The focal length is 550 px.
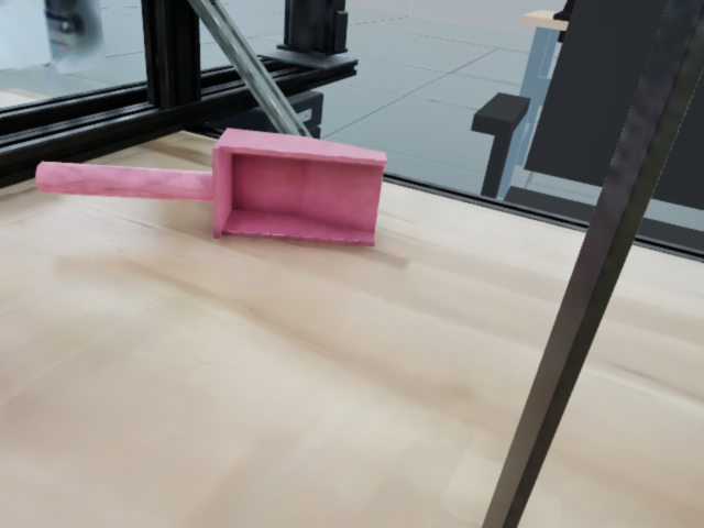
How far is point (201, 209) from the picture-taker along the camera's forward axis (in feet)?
1.01

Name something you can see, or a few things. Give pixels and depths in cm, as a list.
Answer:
- scoop [332, 193]: 29.3 cm

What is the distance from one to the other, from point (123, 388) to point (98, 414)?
12mm

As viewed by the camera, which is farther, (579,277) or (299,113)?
(299,113)

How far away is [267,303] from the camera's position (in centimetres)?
23.5

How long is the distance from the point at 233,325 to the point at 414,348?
0.07m

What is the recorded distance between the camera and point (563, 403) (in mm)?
84

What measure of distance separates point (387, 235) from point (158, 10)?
9.07 inches

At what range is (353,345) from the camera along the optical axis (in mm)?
215

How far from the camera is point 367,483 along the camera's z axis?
15.9 centimetres

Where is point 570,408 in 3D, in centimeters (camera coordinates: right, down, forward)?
(7.9, 5.2, 19.7)

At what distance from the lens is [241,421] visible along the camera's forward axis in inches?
6.88

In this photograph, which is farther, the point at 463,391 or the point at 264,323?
the point at 264,323

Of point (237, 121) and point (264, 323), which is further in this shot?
point (237, 121)

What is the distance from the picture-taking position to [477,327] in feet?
0.77

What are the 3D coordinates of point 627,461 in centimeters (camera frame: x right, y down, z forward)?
(9.0, 6.4, 17.8)

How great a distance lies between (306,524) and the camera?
5.75 inches

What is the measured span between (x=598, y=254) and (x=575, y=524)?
0.11m
